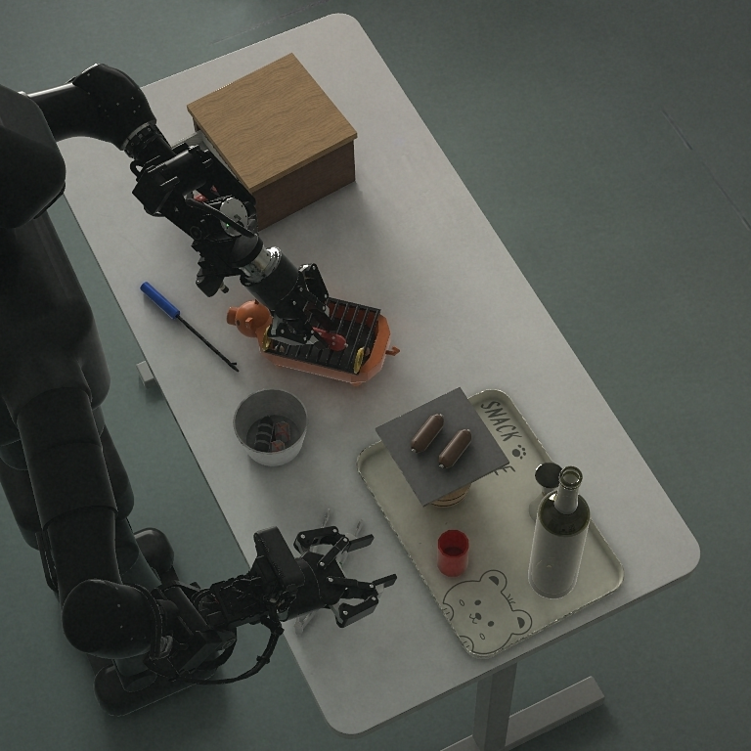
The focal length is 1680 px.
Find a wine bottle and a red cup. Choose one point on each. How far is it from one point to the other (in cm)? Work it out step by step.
Wine bottle: at (565, 550), depth ≈ 225.4 cm
Red cup: at (451, 553), depth ≈ 242.4 cm
Offset across the image ≈ 14.8 cm
Depth offset = 242.4 - 225.4 = 17.0 cm
Straight-line distance = √(offset across the image² + depth offset²) = √(14.8² + 17.0²) = 22.5 cm
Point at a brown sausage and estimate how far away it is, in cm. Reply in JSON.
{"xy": [418, 445], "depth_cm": 236.2}
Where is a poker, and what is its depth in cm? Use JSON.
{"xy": [164, 302], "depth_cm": 265.4}
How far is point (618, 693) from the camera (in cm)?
310.3
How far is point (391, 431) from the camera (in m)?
2.396
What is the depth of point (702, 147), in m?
3.735
